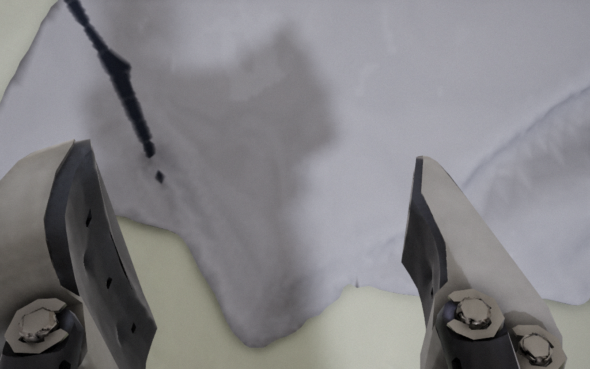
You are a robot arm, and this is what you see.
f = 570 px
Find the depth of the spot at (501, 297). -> 9.5 centimetres
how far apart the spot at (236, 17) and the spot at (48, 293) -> 24.5 centimetres
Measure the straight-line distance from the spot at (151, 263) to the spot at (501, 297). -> 19.8 centimetres
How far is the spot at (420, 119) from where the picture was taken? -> 27.5 centimetres
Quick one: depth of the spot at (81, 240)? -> 9.7 centimetres
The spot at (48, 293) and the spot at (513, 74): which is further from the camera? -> the spot at (513, 74)
